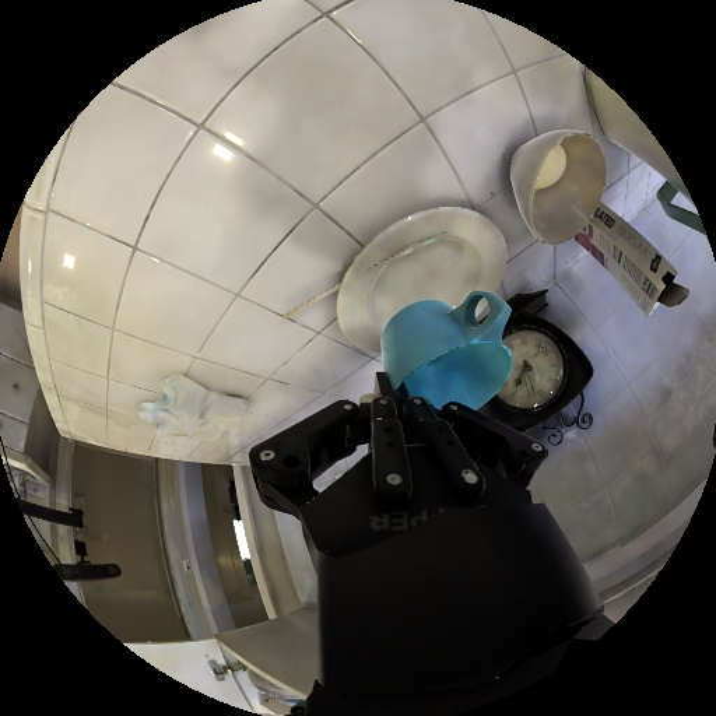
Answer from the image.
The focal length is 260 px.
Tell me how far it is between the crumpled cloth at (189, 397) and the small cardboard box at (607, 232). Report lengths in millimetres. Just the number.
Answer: 601
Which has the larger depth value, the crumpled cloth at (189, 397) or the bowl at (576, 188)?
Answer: crumpled cloth
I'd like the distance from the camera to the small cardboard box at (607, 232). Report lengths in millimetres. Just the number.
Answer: 171
